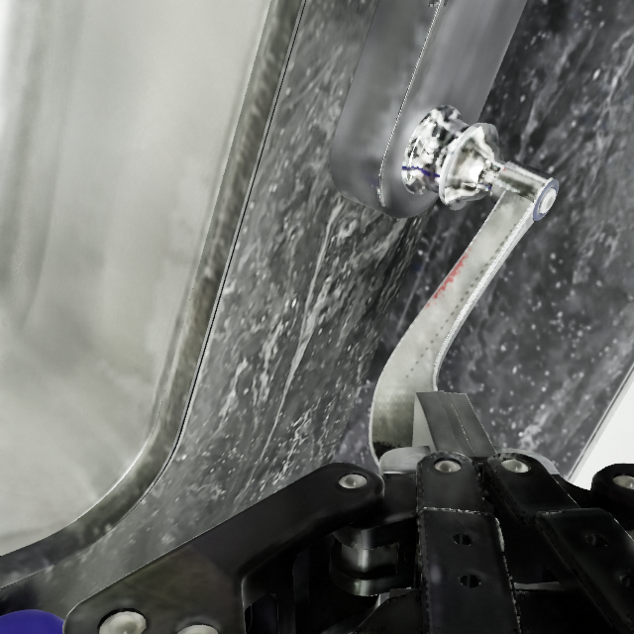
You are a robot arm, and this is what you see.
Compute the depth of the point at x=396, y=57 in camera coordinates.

0.204 m

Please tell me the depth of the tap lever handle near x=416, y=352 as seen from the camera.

0.191 m

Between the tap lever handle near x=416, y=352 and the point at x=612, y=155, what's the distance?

0.120 m

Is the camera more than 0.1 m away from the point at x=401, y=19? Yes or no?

yes

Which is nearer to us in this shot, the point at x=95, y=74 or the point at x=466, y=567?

the point at x=466, y=567

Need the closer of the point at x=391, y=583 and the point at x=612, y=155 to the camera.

the point at x=391, y=583

